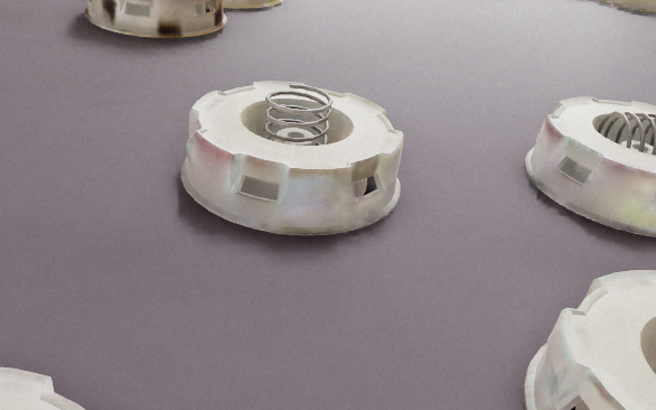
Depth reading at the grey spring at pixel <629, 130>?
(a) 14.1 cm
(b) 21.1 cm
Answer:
b
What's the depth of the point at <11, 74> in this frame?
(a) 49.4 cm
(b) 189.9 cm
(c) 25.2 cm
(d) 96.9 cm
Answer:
c
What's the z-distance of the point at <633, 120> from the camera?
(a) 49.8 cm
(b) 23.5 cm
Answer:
b
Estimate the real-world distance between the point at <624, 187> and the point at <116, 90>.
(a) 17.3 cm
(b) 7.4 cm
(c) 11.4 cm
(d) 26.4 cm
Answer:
a
